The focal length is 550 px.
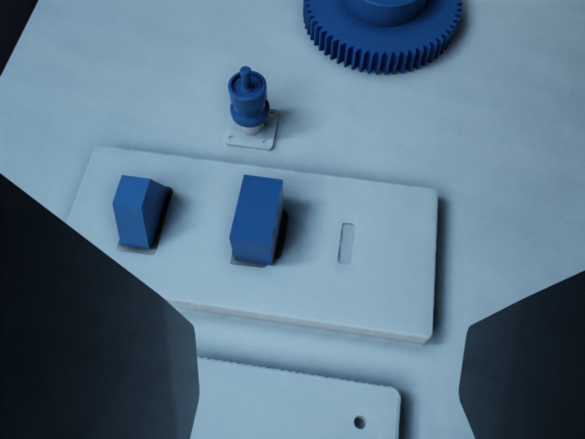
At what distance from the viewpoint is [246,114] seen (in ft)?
0.603

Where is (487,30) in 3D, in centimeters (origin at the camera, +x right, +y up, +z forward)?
(7.9, 7.7, 22.2)

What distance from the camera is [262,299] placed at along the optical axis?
16.2 cm

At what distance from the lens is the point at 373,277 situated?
0.165 meters

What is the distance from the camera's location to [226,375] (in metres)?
0.153

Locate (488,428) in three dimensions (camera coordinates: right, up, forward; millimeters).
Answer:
(23, -25, 64)

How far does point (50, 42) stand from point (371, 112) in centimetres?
13.1

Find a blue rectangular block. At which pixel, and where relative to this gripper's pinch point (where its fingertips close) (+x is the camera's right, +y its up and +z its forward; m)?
[249,215], offset (-0.017, 0.020, 0.082)

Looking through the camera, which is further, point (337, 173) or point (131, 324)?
point (337, 173)

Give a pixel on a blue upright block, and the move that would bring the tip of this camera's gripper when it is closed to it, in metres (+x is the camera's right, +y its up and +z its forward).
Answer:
(147, 200), offset (-0.048, 0.024, 0.086)

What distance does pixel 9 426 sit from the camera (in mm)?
28

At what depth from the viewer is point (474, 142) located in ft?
0.649

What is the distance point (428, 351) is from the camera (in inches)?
6.47

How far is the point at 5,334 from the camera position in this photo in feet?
0.090

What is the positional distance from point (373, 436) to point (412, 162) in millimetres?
94

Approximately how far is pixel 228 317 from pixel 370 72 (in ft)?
0.357

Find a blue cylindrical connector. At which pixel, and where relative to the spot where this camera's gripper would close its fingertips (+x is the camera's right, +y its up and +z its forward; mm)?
(249, 105), offset (-19, 56, 104)

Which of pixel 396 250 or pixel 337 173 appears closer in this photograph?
pixel 396 250

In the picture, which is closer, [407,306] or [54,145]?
[407,306]
